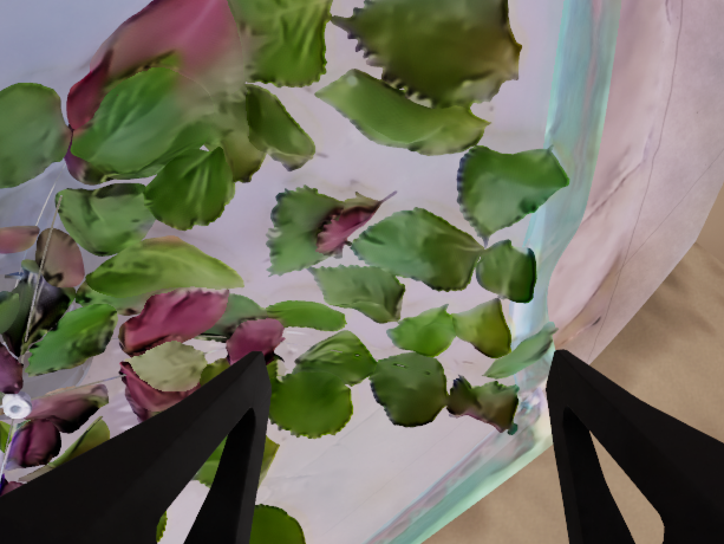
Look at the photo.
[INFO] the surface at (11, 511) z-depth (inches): 1.8
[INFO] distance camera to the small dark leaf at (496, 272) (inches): 12.4
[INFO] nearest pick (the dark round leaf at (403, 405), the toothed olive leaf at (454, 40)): toothed olive leaf
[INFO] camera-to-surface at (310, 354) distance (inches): 16.4
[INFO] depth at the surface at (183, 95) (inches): 8.1
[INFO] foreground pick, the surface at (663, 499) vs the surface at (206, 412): surface at (663, 499)
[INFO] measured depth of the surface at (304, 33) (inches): 7.6
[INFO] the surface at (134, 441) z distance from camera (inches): 2.7
